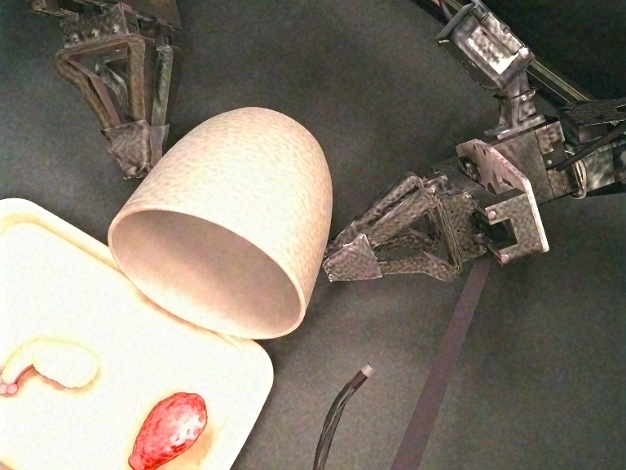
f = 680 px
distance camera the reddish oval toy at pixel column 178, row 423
41.0 centimetres
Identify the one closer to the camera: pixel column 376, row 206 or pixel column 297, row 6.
Pixel column 376, row 206
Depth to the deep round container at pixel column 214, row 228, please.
47.5 centimetres
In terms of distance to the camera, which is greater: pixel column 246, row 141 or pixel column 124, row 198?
Pixel column 124, row 198
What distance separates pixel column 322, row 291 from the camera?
48.6 centimetres
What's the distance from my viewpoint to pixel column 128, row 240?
41.7 centimetres
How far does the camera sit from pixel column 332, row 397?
47.0 centimetres
